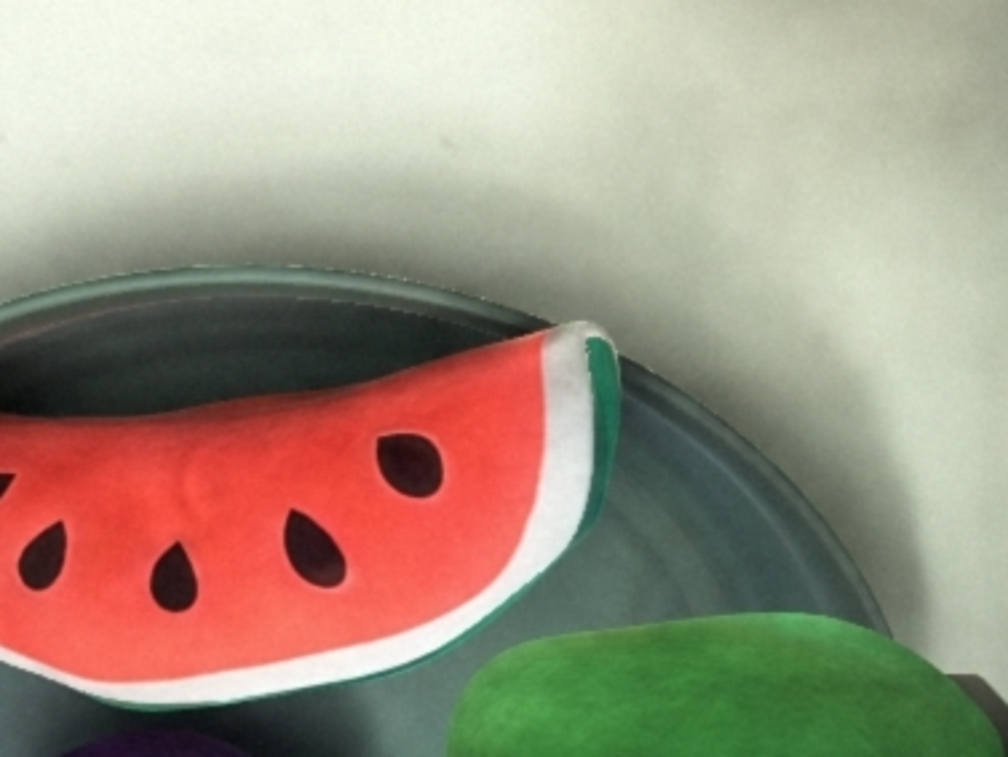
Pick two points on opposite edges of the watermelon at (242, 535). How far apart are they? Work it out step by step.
True size ≈ 5.1 cm
Endpoints: (225, 401), (263, 697)
Size in pixels = √((263 − 225)² + (697 − 401)²) = 298 px
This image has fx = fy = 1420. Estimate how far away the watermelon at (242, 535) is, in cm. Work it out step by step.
Distance = focal length × true size / size in pixels = 1420 × 5.1 / 298 = 24.3 cm
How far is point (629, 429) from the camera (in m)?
0.269
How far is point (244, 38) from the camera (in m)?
0.245
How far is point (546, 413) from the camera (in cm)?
21.4
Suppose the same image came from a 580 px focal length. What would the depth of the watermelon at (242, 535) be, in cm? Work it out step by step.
Distance = focal length × true size / size in pixels = 580 × 5.1 / 298 = 9.9 cm
